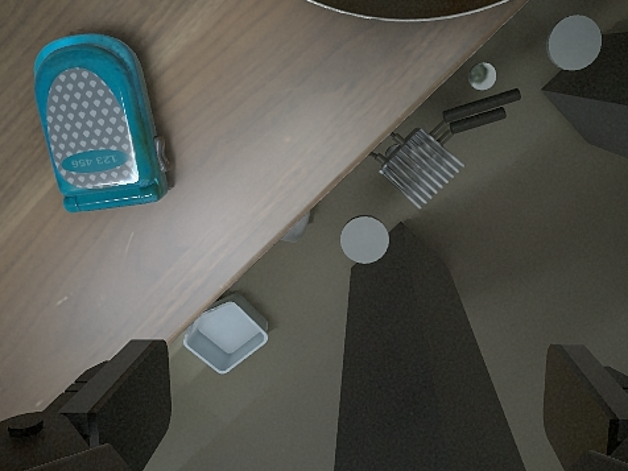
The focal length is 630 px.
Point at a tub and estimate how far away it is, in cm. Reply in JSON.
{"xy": [228, 335], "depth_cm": 131.9}
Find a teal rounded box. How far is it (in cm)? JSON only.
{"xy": [91, 91], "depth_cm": 31.0}
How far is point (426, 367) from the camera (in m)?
0.665
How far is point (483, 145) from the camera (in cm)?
121.4
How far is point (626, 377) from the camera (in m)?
0.130
